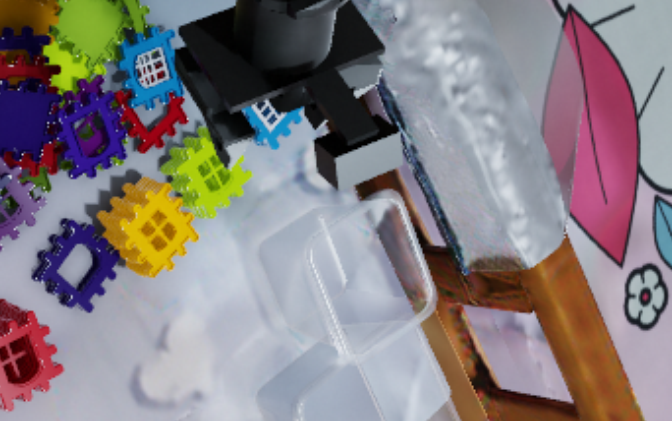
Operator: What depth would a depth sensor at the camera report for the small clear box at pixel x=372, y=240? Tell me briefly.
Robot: Depth: 1.238 m.
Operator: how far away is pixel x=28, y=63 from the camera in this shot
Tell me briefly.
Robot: 1.072 m from the camera.
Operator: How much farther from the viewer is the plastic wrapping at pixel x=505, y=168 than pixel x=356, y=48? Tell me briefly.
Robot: About 0.327 m.
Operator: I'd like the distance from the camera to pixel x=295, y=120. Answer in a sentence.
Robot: The camera is 1.212 m from pixel x=295, y=120.
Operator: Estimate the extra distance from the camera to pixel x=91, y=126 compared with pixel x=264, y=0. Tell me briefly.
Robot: Roughly 0.248 m.
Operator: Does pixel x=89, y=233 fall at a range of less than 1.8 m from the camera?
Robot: Yes
